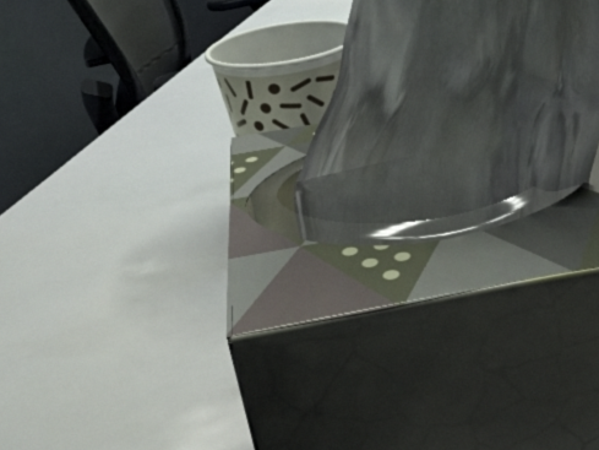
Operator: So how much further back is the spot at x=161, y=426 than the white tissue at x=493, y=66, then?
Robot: 6.1 inches
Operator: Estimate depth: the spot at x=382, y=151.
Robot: 7.3 inches
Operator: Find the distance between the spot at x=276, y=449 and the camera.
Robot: 6.7 inches
